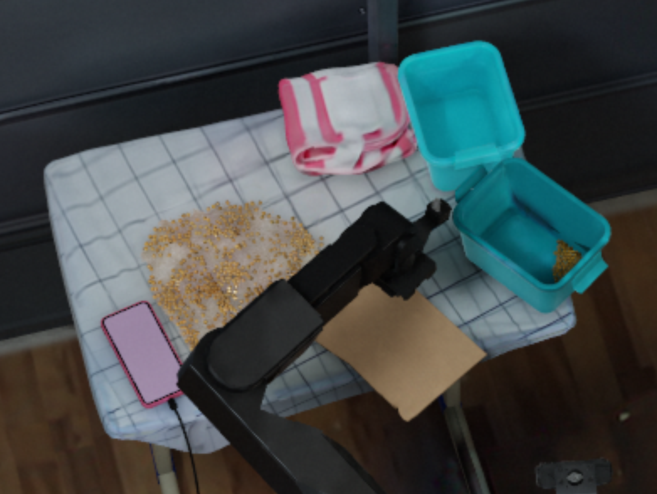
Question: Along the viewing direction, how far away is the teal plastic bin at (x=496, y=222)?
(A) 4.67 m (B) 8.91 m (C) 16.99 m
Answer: A

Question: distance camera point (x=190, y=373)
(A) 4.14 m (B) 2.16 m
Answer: A

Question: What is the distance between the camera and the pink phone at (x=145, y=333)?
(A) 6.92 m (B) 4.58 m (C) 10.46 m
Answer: B

